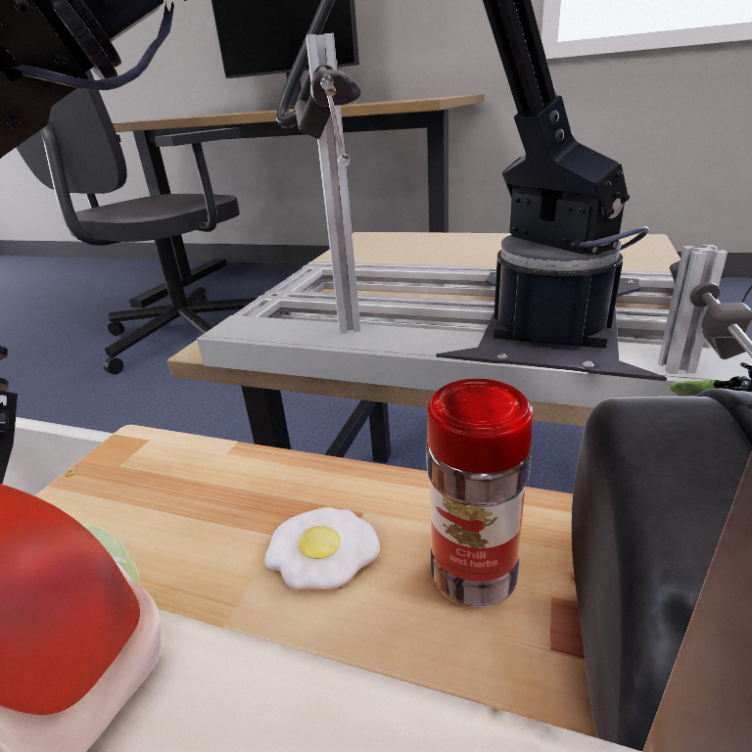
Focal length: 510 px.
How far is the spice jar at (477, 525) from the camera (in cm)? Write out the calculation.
True size: about 4.0 cm
Edge pixels: (430, 521), (520, 530)
Size in pixels = sqrt((520 - 430)^2 + (530 - 521)^2) = 90 px
Distance from the camera = focal length * true size / size in pixels = 510 * 4.0 / 90 = 22.7 cm
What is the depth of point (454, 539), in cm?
22.3
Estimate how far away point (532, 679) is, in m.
0.211
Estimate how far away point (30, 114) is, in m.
0.226
